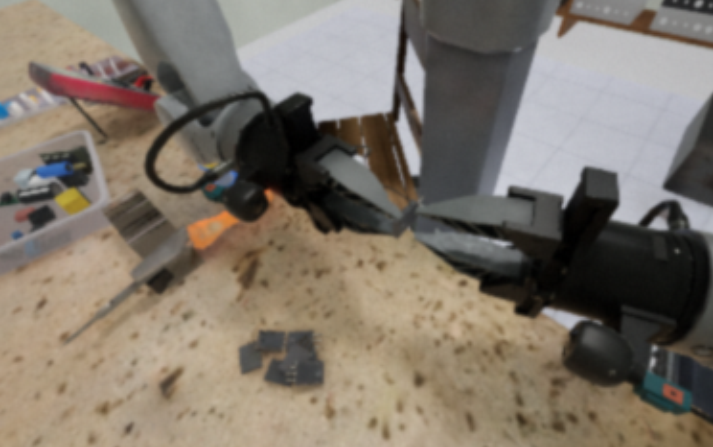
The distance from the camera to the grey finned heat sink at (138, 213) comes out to 421 mm.
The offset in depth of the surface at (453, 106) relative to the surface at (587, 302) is 286 mm.
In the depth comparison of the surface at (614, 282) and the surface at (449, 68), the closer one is the surface at (614, 282).
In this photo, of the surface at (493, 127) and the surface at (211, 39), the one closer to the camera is the surface at (211, 39).
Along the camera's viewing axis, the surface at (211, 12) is 335 mm out.
